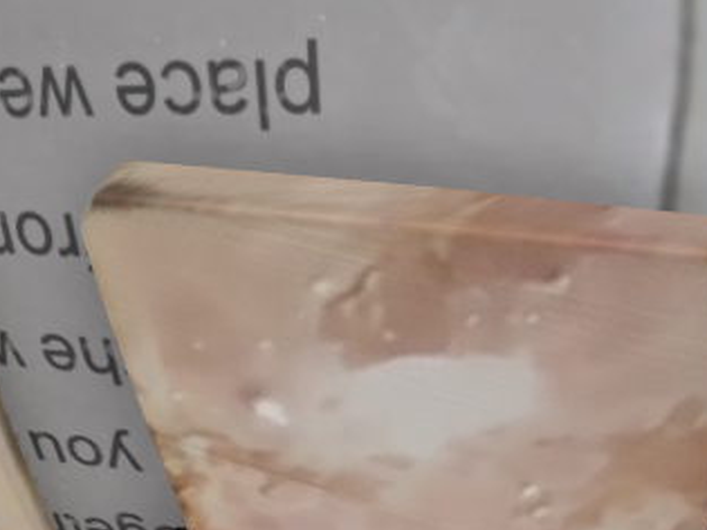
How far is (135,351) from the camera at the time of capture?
8.5cm

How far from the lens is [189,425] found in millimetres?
90

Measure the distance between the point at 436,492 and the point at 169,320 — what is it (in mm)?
35

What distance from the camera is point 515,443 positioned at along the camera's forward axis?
0.281 ft

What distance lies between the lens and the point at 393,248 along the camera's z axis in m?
0.075

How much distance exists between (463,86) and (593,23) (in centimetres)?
1.5

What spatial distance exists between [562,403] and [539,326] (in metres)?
0.010

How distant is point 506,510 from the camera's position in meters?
0.091

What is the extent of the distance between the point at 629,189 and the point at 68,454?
8.9 cm

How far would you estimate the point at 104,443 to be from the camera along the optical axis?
118 mm

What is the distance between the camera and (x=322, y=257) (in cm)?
7.6

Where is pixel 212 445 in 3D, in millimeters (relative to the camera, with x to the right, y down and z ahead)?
(-16, 20, 91)

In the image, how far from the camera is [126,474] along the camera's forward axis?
12.1 centimetres

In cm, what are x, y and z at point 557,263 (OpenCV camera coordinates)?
(1.8, 0.0, 7.3)
